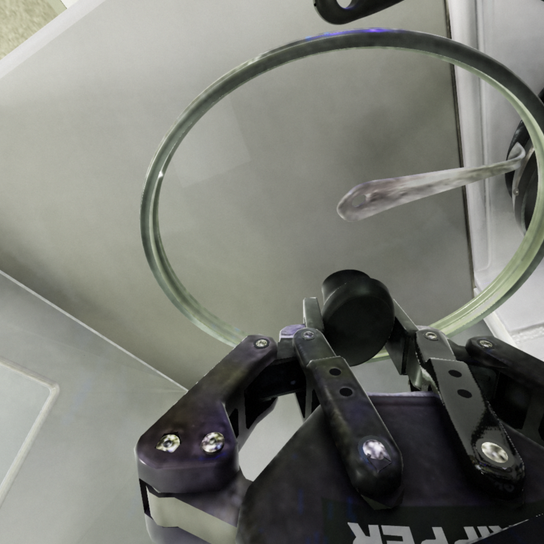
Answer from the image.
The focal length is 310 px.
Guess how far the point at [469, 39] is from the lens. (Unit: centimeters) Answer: 25.1 cm
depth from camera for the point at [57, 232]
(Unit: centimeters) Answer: 41.8 cm
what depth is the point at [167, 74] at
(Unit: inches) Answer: 11.2 in
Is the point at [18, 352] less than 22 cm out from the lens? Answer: no
